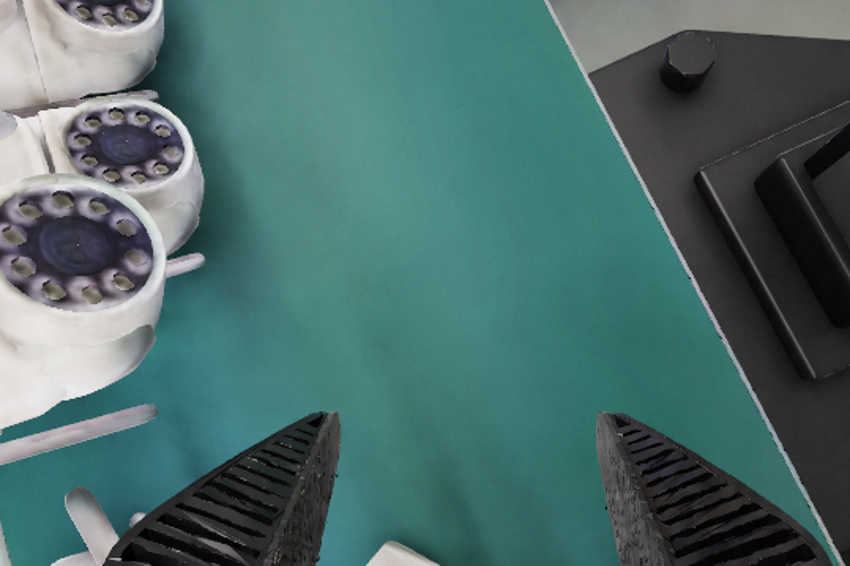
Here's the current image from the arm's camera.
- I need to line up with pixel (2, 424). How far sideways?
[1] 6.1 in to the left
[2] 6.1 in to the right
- [1] 6.1 in to the left
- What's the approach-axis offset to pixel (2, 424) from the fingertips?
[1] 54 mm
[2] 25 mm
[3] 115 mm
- [1] 54 mm
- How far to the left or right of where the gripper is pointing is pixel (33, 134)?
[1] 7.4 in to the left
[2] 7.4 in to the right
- [1] 7.4 in to the left
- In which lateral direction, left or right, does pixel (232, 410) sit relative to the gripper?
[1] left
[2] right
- [1] left
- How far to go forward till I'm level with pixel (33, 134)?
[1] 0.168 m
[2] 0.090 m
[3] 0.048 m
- [1] 0.168 m
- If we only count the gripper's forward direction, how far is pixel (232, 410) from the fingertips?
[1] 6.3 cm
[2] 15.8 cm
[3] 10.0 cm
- [2] 15.8 cm
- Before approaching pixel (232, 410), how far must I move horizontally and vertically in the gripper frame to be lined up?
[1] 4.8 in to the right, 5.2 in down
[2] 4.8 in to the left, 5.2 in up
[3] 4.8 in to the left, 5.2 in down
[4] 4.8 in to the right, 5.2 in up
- [3] 4.8 in to the left, 5.2 in down
